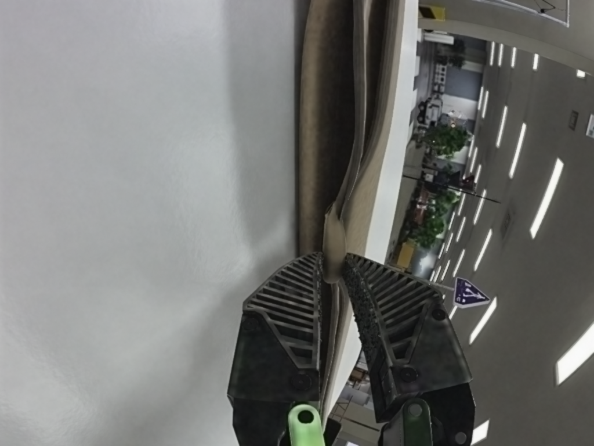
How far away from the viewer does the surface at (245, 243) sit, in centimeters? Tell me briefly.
The surface at (245, 243) sits 12.0 centimeters from the camera.
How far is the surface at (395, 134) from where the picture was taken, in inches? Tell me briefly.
The surface at (395, 134) lies at roughly 14.4 inches from the camera.
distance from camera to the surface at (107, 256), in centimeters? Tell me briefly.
The surface at (107, 256) lies at roughly 6.3 centimeters from the camera.
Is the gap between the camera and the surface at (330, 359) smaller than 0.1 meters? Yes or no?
No.
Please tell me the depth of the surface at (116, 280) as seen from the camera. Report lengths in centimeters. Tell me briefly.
The camera is separated from the surface at (116, 280) by 6.7 centimeters.
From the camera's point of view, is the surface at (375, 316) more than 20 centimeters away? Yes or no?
No.
